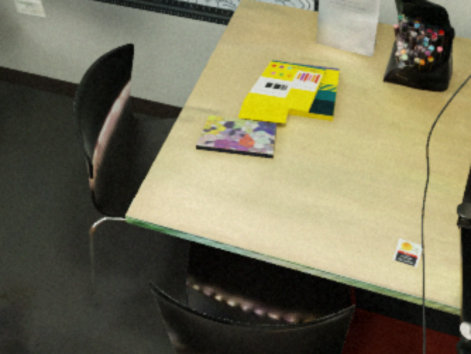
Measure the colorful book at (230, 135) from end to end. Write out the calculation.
Real size ≈ 19.9 cm
Edge pixels: (201, 132), (274, 141)
Size in the image = √((274 − 201)² + (141 − 132)²) = 74 px
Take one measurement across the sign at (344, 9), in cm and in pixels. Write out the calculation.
Real size ≈ 17.7 cm
Edge pixels: (318, 6), (379, 14)
Size in the image = √((379 − 318)² + (14 − 6)²) = 62 px
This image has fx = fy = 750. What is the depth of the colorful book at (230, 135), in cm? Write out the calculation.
Depth = focal length × real size ÷ size in the image = 750 × 19.9 ÷ 74 = 201.7 cm
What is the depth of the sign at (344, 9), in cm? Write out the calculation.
Depth = focal length × real size ÷ size in the image = 750 × 17.7 ÷ 62 = 214.1 cm
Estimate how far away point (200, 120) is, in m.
2.100
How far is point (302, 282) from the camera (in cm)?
207.6
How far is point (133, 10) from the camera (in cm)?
275.6
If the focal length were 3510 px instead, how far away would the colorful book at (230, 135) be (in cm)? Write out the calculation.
Depth = focal length × real size ÷ size in the image = 3510 × 19.9 ÷ 74 = 943.9 cm
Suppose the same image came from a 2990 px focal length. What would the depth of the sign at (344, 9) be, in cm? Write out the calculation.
Depth = focal length × real size ÷ size in the image = 2990 × 17.7 ÷ 62 = 853.6 cm
